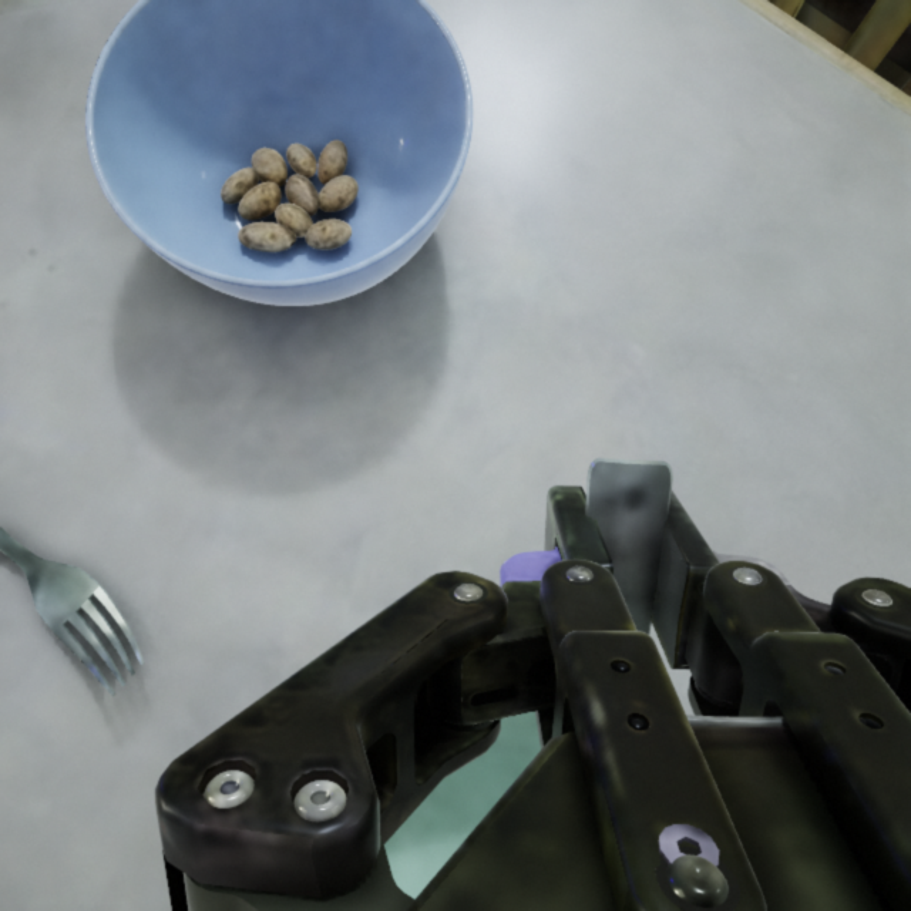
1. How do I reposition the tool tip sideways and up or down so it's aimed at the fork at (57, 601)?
Move 20.4 cm left and 10.1 cm down to align with the fork at (57, 601).
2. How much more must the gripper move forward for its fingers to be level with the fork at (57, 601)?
13.0 cm ahead.
